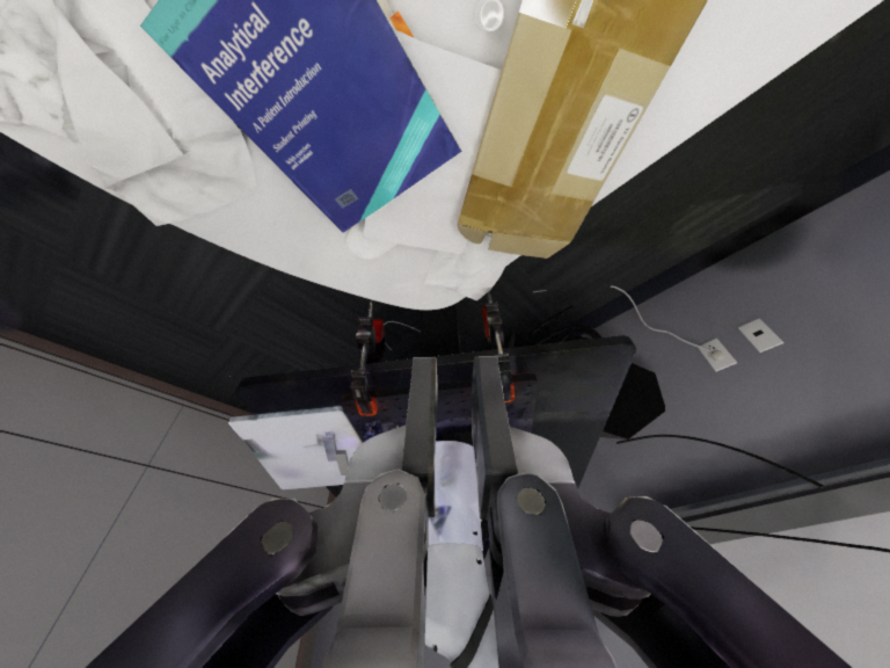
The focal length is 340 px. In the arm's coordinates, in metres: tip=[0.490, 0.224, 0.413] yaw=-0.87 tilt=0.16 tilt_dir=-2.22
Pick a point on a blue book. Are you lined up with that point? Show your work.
Blue book: pixel (304, 82)
Where the gripper would land: (436, 110)
Gap right in the picture ≈ -0.128 m
Gap up in the picture ≈ 0.023 m
Picture right, in the arm's axes = (cos(yaw), sin(yaw)) = (cos(-0.87), sin(-0.87)) = (0.645, -0.764)
Picture up, in the arm's axes = (-sin(yaw), cos(yaw)) = (0.764, 0.645)
Move = gap right · picture right + gap up · picture up = -0.128 · (0.645, -0.764) + 0.023 · (0.764, 0.645) = (-0.065, 0.113) m
New position = tip + move = (0.490, 0.224) + (-0.065, 0.113) = (0.425, 0.337) m
Length of the move = √((-0.065)² + 0.113²) = 0.130 m
Lined up (within 0.02 m)? 0.130 ≥ 0.02, so no
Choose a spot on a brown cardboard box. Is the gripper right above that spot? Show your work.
Brown cardboard box: pixel (591, 48)
Where the gripper would land: (436, 110)
Gap right in the picture ≈ 0.138 m
Gap up in the picture ≈ 0.049 m
Picture right, in the arm's axes = (cos(yaw), sin(yaw)) = (cos(-0.87), sin(-0.87)) = (0.645, -0.764)
Picture up, in the arm's axes = (-sin(yaw), cos(yaw)) = (0.764, 0.645)
Move = gap right · picture right + gap up · picture up = 0.138 · (0.645, -0.764) + 0.049 · (0.764, 0.645) = (0.126, -0.074) m
New position = tip + move = (0.490, 0.224) + (0.126, -0.074) = (0.616, 0.150) m
Length of the move = √(0.126² + (-0.074)²) = 0.146 m
Lined up (within 0.02 m)? 0.146 ≥ 0.02, so no
